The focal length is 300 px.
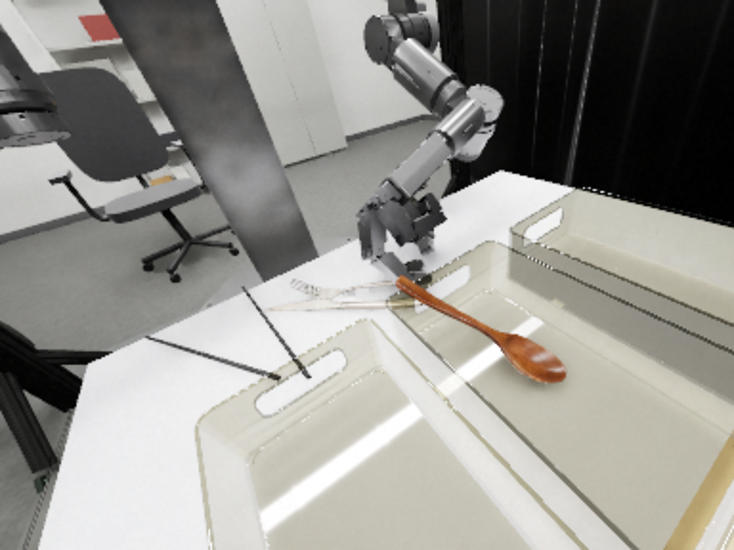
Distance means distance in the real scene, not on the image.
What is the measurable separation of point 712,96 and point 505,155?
3.872 ft

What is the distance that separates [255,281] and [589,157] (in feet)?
5.430

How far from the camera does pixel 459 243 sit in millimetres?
468

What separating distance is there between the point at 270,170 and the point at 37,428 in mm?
1169

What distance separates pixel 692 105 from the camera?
86.9 centimetres

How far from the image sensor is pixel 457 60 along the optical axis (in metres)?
1.295

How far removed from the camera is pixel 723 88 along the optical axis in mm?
773

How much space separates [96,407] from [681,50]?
1.746 m

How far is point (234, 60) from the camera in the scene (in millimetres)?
509

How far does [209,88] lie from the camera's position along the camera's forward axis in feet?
1.679

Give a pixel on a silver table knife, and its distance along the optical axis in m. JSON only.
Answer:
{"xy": [367, 306], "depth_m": 0.393}

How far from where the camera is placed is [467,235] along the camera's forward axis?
480mm

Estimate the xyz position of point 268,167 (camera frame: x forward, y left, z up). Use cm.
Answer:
(60.2, 17.8, 20.9)

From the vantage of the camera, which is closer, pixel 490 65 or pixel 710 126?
pixel 710 126

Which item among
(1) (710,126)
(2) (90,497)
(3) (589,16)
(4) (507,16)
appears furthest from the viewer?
(4) (507,16)

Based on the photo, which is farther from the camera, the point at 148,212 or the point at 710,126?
the point at 148,212

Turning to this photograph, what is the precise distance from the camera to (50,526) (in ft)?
0.940

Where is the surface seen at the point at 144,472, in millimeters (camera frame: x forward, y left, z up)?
(301, 197, -180)

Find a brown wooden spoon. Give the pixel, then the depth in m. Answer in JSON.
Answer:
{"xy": [543, 361], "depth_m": 0.269}
